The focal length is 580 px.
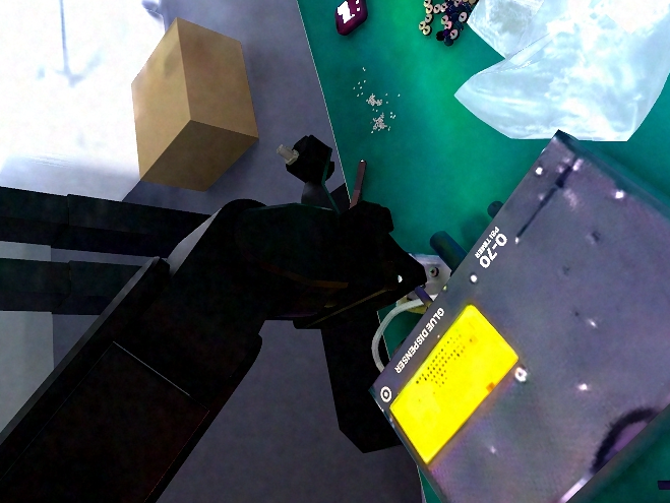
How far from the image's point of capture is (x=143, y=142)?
2259mm

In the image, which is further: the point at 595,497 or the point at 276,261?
the point at 595,497

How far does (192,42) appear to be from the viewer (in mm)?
2149

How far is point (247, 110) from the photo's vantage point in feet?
7.16

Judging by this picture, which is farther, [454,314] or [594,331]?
[454,314]

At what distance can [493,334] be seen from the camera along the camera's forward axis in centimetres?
37.3

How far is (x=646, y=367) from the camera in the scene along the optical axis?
0.30 metres

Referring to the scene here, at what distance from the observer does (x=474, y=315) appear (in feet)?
1.27

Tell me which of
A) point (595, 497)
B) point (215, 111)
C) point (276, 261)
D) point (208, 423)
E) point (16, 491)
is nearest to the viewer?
point (16, 491)

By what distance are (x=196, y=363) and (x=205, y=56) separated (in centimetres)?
205.4

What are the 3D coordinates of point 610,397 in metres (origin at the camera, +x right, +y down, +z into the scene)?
(0.150, 0.079, 0.315)

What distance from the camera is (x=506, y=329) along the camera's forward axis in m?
0.37

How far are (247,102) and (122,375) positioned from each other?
6.653ft

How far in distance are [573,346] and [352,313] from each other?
0.16 meters

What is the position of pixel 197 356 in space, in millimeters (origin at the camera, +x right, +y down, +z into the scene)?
(-72, 55, 308)

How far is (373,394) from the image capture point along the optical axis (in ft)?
1.47

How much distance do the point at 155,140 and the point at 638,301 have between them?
2098 mm
